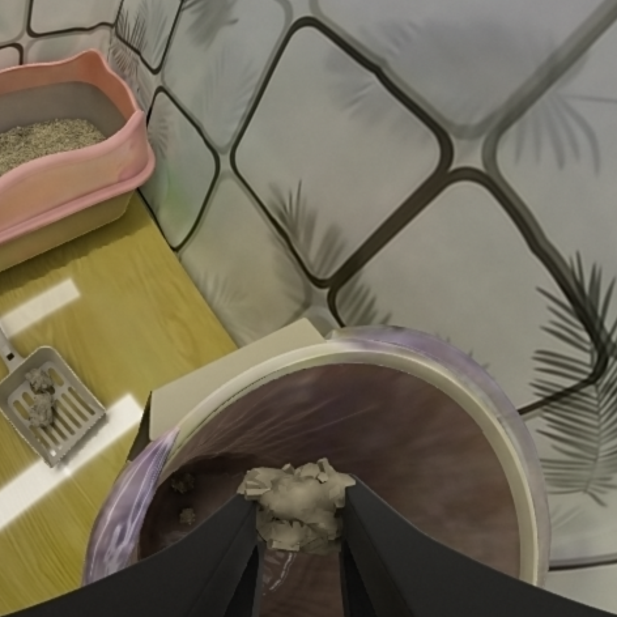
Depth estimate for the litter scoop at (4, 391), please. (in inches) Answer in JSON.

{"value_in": 11.1}

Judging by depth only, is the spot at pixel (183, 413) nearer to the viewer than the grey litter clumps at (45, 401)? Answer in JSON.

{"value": true}

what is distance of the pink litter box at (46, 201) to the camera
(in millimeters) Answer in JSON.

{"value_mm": 308}

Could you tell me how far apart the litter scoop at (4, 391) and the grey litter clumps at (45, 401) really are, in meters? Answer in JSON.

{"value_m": 0.059}

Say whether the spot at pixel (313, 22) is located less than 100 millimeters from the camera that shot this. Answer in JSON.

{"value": false}

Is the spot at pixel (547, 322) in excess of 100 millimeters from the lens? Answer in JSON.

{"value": true}

